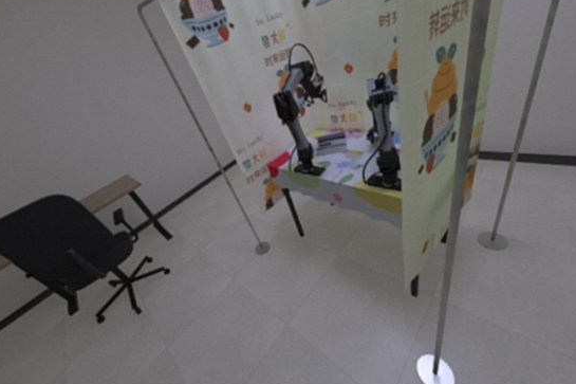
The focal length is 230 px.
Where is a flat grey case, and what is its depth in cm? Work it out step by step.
Pixel: (329, 145)
Opposite edges: (317, 146), (345, 141)
Size in pixels = sqrt((345 - 317)^2 + (146 - 141)^2) = 28 px
Real size: about 18.7 cm
Distance = focal length * real size / size in pixels = 230 * 18.7 / 28 = 153.6 cm
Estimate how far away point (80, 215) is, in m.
1.474
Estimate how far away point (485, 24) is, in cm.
32.1
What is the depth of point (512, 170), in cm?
113.1
